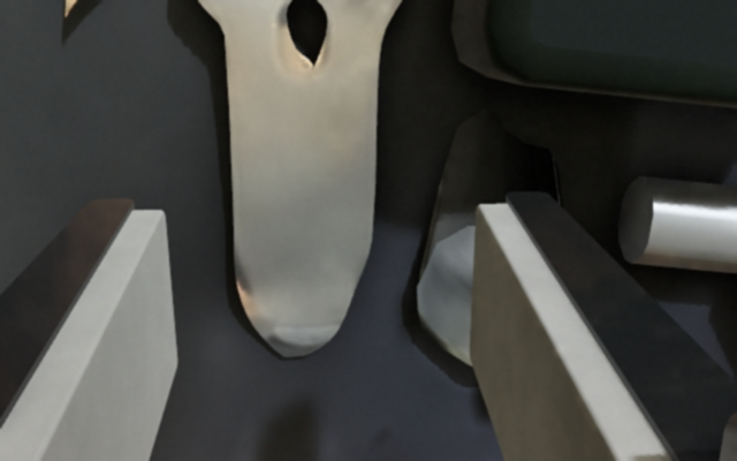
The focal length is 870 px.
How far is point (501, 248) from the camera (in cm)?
7.5
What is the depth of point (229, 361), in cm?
14.5
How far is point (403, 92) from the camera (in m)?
0.137
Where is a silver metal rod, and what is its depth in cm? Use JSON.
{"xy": [698, 214], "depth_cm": 13.1}
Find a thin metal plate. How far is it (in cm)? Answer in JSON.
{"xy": [294, 301], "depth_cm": 13.9}
